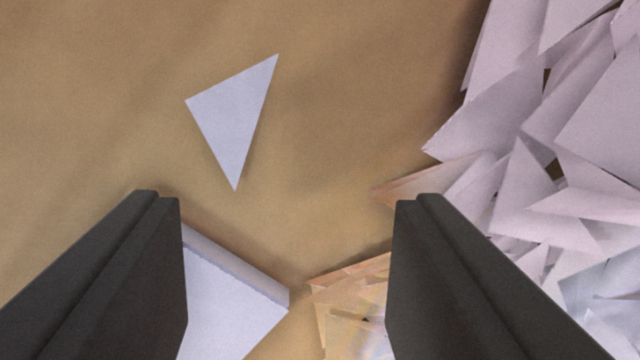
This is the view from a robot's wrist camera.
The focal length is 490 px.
Question: Can you tell me whether the small white paper triangle @ (247, 89) or point (97, 324) is closer to the camera? Tell me briefly.
Answer: Point (97, 324) is nearer the lens.

Question: Let me know the depth of point (279, 23). Tell me briefly.
Answer: Depth: 9.0 centimeters.

Question: What depth would a depth sensor at the camera report for point (544, 150)? Tell me briefly.
Answer: 9.6 centimeters.

Question: Camera-to-point (225, 6) range? Tell me briefly.
Answer: 8.8 centimeters or so.

Question: Find the depth of point (638, 205). Tell me briefly.
Answer: I'd say 8.3 centimeters.

Question: Could you estimate how far point (250, 25) is from the camera? Tell me briefly.
Answer: Roughly 9.0 centimeters.

